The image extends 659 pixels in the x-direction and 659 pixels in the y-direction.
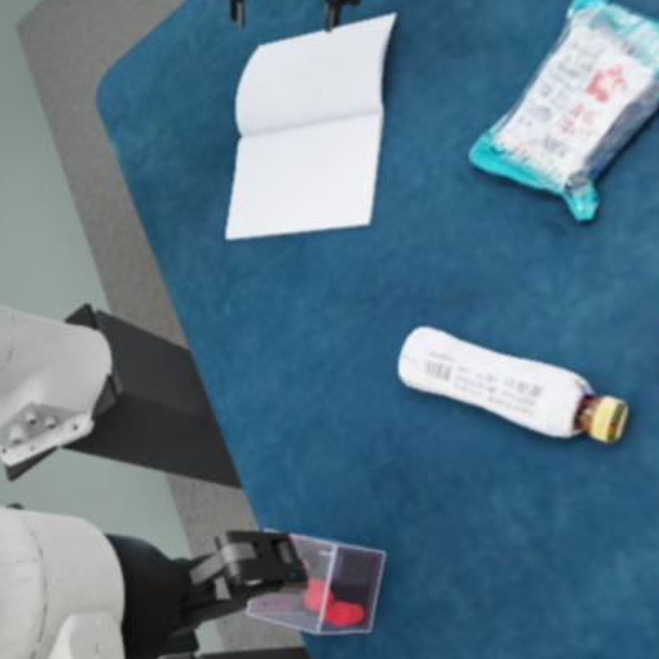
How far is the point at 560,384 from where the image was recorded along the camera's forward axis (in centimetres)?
68.7

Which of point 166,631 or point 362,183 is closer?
point 166,631

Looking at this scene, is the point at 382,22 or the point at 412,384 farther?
the point at 382,22

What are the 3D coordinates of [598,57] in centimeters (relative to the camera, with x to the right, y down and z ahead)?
(27.7, -27.9, 79.5)

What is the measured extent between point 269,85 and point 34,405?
509 millimetres

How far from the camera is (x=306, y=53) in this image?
103.6cm

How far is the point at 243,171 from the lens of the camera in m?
1.048

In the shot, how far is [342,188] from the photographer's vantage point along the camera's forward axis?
95.7 cm

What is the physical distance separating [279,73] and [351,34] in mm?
105

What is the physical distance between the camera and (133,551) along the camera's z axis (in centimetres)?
39.4

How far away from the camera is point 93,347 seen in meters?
1.055

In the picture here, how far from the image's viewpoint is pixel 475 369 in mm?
734

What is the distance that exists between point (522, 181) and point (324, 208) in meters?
0.254

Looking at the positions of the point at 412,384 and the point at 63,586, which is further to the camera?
the point at 412,384

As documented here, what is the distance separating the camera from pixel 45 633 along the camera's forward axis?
319 mm

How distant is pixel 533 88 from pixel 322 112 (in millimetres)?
282

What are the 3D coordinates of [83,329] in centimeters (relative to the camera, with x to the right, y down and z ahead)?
(-33.0, 0.1, 108.0)
